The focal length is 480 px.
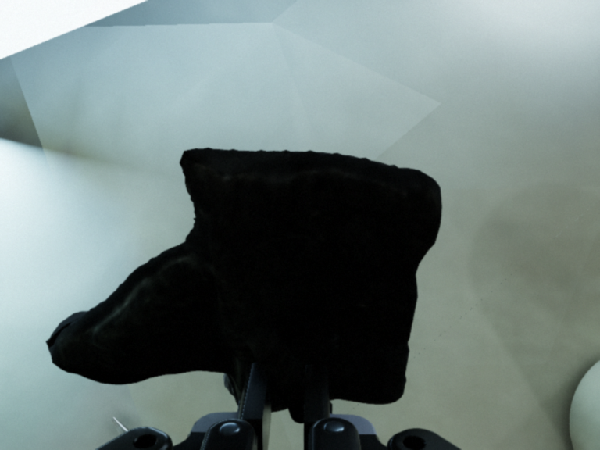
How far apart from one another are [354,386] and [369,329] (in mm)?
21

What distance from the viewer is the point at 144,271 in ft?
0.60

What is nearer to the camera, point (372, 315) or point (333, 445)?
point (333, 445)

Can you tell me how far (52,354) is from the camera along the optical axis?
188 mm

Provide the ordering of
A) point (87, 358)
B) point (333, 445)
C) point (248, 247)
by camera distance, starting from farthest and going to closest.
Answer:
point (87, 358)
point (248, 247)
point (333, 445)

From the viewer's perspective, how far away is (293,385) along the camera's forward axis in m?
0.14

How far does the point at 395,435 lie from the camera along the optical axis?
0.11 meters

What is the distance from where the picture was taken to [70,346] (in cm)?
18.1

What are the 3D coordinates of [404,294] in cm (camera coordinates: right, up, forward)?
(3.7, -2.4, 17.1)

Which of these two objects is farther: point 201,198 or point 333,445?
point 201,198

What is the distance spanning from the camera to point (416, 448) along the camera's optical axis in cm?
11.7

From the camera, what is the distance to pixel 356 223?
0.17 m

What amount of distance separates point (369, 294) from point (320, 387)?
40 millimetres

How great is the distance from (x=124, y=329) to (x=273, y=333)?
0.193ft

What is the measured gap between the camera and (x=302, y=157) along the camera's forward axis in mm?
173

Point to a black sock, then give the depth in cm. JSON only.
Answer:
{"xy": [297, 281], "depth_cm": 16.1}

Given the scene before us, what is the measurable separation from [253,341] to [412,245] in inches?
2.52

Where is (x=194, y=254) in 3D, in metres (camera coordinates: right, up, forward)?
(-0.038, -0.011, 0.173)
